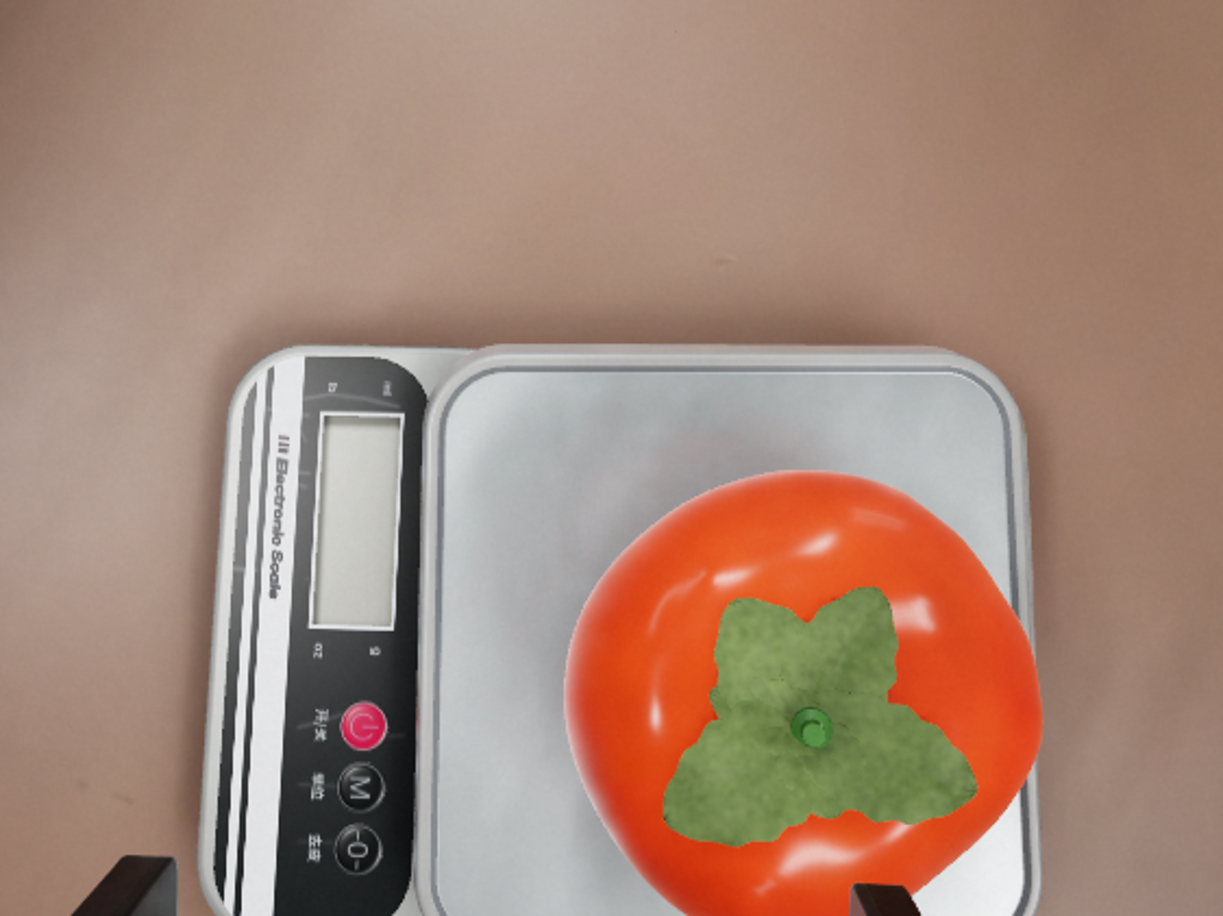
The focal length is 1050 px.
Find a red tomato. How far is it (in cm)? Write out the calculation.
Position in the image: (843, 732)
Opposite edges: (611, 838), (981, 561)
Size in the image = √((981 − 611)² + (838 − 561)²) = 462 px
Real size ≈ 8.4 cm
Depth = focal length × real size ÷ size in the image = 1050 × 8.4 ÷ 462 = 19.1 cm
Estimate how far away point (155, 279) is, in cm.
29.3
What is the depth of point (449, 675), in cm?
24.5
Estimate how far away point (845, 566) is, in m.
0.187
